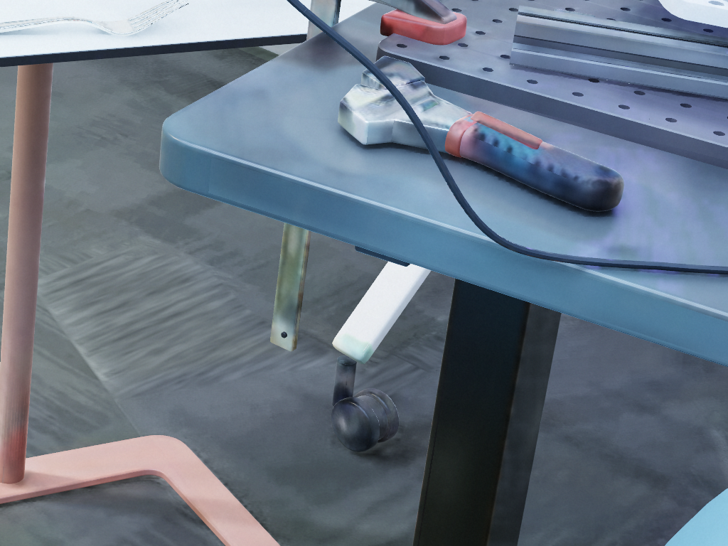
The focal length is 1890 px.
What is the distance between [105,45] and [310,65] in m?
0.400

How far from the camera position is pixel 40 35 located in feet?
4.490

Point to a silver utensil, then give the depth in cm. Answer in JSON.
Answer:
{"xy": [119, 29], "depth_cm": 139.0}

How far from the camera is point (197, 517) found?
76.21 inches

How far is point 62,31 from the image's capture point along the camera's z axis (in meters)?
1.381

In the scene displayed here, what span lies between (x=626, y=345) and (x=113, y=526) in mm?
763

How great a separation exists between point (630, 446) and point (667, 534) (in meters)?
0.172

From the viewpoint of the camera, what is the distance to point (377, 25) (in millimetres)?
1071

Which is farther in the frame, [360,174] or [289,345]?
[289,345]

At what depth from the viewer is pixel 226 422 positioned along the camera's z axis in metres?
2.103

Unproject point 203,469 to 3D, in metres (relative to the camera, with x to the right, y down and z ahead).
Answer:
(-0.169, 0.208, 1.995)

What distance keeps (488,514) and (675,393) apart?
3.628 ft

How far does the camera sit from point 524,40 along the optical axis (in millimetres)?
1000

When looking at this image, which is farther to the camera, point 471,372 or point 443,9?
point 471,372

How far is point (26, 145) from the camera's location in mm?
1721

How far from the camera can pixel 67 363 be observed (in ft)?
7.146

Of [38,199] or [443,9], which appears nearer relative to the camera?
[443,9]

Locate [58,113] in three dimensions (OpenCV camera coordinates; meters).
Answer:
(-0.456, -0.238, 2.820)
